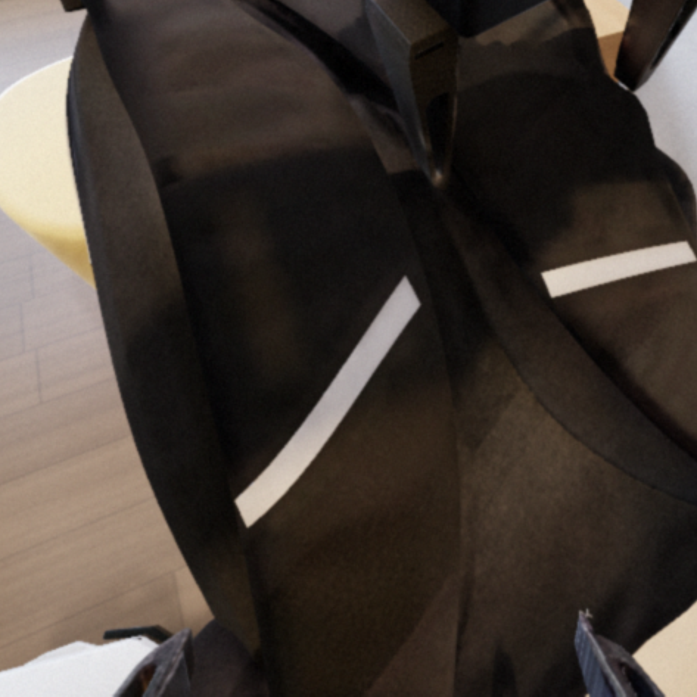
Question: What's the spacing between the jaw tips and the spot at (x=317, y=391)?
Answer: 70 mm

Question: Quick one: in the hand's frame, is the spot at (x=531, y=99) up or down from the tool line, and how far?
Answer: Up: 145 mm

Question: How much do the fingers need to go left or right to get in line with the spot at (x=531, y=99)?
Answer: Right: 58 mm

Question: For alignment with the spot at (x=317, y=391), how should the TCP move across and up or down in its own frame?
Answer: Left: 23 mm; up: 48 mm

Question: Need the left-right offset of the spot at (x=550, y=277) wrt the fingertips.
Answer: Right: 58 mm

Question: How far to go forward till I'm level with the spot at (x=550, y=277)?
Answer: 78 mm

